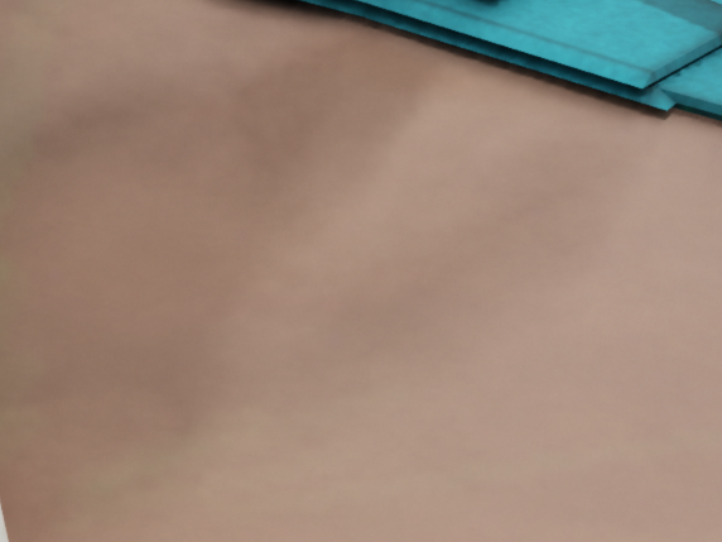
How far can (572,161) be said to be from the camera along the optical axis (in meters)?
1.09

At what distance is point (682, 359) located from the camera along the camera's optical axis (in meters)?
1.00

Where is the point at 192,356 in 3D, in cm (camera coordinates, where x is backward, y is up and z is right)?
(-98.1, -1.8, -3.6)

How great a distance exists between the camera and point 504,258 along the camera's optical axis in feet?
3.40

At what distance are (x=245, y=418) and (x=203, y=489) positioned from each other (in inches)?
1.29

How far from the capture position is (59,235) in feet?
3.37

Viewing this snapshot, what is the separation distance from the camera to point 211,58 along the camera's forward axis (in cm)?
112.2

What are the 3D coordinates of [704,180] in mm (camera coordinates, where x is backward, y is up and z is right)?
(-1085, 22, 82)

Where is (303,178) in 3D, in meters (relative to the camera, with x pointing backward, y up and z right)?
(-1.067, 0.022, -0.013)

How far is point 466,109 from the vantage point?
1110 mm

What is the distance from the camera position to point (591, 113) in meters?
1.11

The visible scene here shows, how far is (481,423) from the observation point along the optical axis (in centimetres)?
96.5

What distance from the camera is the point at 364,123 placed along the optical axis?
1.10 m
